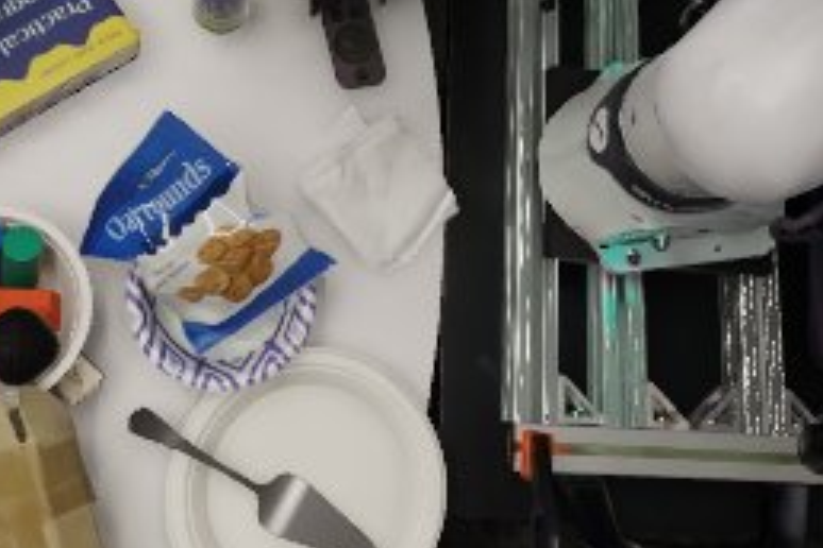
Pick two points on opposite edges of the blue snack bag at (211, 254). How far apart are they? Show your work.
Physical size ≈ 16.7 cm
Endpoints: (114, 175), (274, 305)
Size in the image = √((274 - 114)² + (305 - 175)²) = 206 px
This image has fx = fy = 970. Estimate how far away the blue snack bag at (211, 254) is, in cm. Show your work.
Depth = focal length · physical size / size in the image = 970 · 16.7 / 206 = 78.6 cm
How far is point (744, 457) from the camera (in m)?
0.82
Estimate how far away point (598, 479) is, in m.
0.80
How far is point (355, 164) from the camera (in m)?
0.85
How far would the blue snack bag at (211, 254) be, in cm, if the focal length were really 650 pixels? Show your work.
Depth = focal length · physical size / size in the image = 650 · 16.7 / 206 = 52.7 cm
